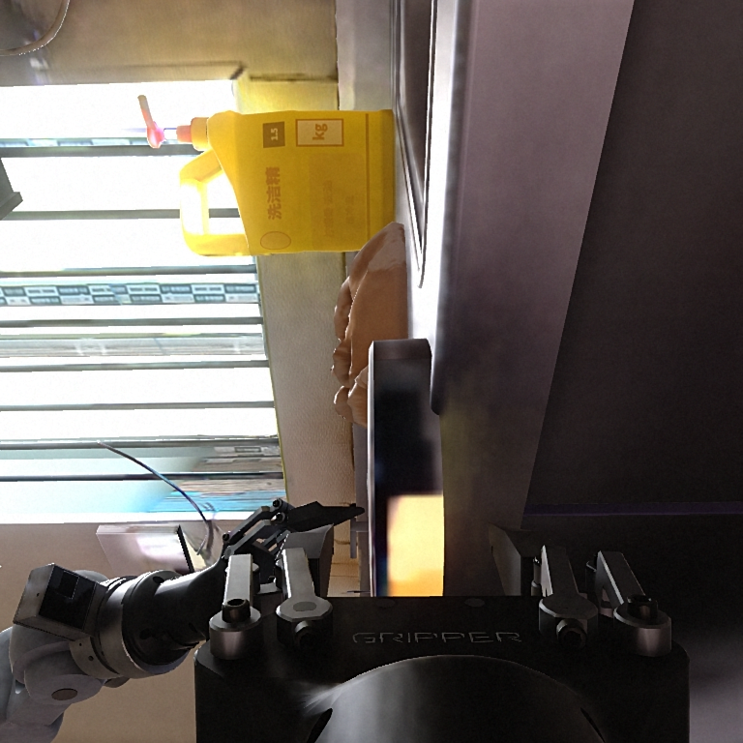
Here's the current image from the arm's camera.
Estimate the gripper-frame move that brings the fingertips to the surface at (365, 241). In metres, please. Leave out the unit. Count right and down and forward as positive.
-0.027, -0.178, 0.411
Could you tell me the side and height adjustment to line the gripper up with the surface at (698, 455) in metres? Leave out the unit. Positive means right and down.
0.140, -0.017
Robot, how far forward along the gripper's axis is the surface at (698, 455) from your fingertips in metres? Leave out the unit.
0.058
the surface at (49, 639) less than 0.64m from the end effector fingertips
(yes/no)
yes
